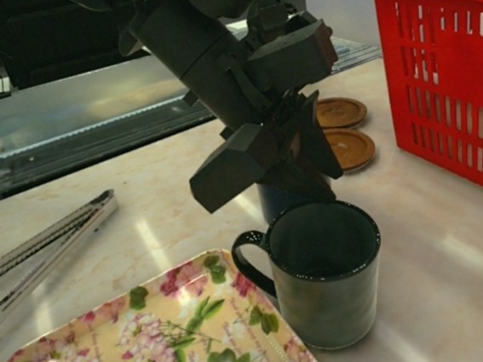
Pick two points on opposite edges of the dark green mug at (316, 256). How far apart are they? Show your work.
True span: about 11.6 cm
Endpoints: (278, 214), (373, 320)
Span in pixels = sqrt((373 - 278)^2 + (320 - 214)^2) = 142 px
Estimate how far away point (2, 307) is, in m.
0.373
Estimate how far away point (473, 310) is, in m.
0.338
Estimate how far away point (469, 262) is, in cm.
38.2
